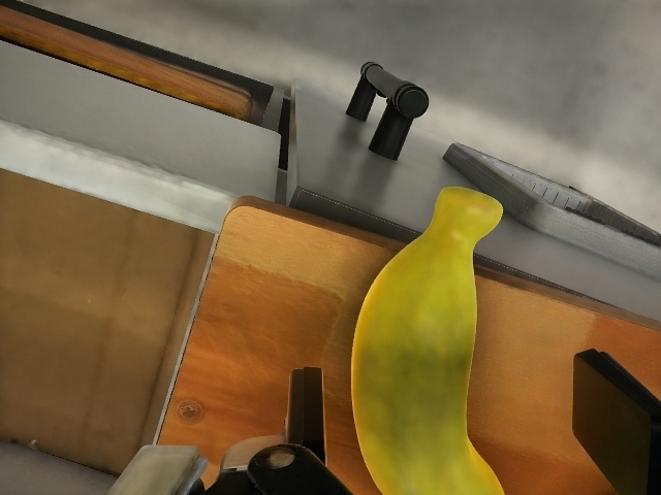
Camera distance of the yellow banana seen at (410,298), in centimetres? Approximately 16.3 centimetres
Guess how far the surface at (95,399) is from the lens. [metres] Approximately 0.300 metres
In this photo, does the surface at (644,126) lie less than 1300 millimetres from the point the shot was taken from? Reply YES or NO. YES
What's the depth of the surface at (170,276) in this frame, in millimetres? Approximately 272 millimetres
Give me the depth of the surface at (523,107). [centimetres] Approximately 74.5 centimetres
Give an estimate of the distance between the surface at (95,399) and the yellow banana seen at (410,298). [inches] Approximately 7.4 inches
